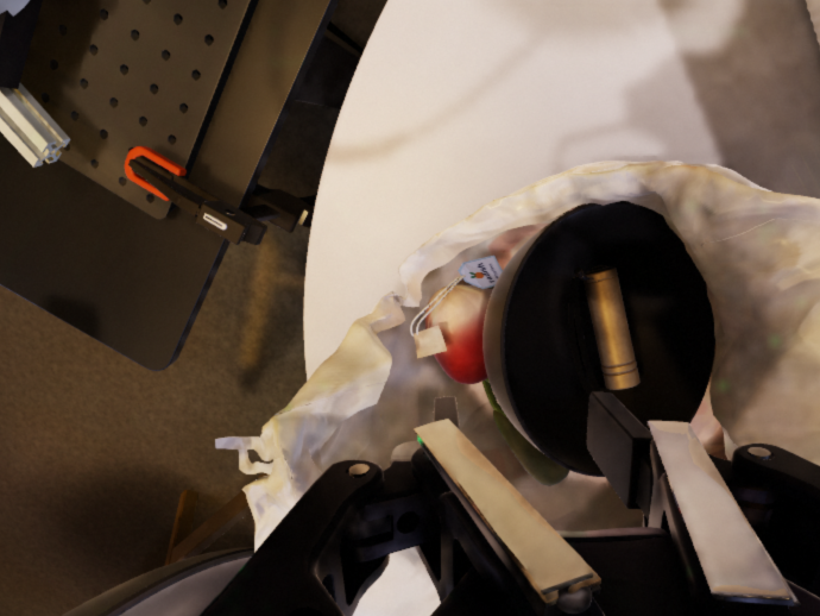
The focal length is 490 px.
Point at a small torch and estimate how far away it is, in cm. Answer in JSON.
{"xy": [601, 293], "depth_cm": 34.5}
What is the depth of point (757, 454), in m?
0.119
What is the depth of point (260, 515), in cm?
27.2
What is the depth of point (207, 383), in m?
1.334
